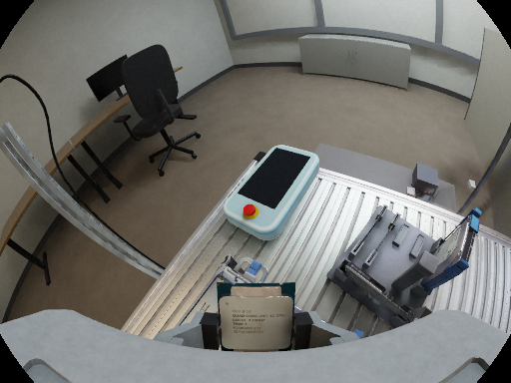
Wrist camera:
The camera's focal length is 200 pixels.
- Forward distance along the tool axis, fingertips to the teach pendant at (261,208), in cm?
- 33.0 centimetres
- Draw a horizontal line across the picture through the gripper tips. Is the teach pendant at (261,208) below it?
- No
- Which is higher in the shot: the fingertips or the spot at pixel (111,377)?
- The fingertips
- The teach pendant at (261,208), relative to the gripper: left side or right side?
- Right
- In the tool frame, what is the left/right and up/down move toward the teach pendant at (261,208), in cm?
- 1.4 centimetres right; 7.3 centimetres up
